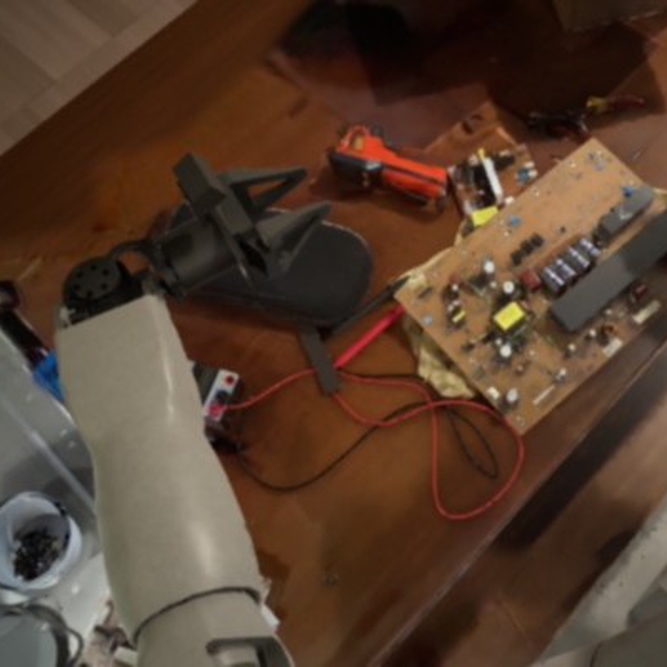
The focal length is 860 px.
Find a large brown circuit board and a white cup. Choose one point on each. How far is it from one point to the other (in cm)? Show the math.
Large brown circuit board: at (647, 255), depth ≈ 101.8 cm
White cup: at (25, 512), depth ≈ 93.6 cm
Offset across the image ≈ 75.6 cm
Depth offset = 101.8 - 93.6 = 8.2 cm
Total distance = √(offset across the image² + depth offset²) = √(75.6² + 8.2²) = 76.0 cm
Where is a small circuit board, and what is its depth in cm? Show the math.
Position in the image: (487, 189)
Opposite edges: (458, 200), (533, 162)
Size in the image = √((533 - 458)² + (200 - 162)²) = 84 px
Actual size ≈ 11.0 cm
Distance = focal length · actual size / size in the image = 860 · 11.0 / 84 = 112.6 cm
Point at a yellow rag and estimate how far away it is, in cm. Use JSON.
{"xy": [451, 374], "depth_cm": 99.9}
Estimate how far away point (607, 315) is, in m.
1.02
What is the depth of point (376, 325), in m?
1.03
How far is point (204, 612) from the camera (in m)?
0.58
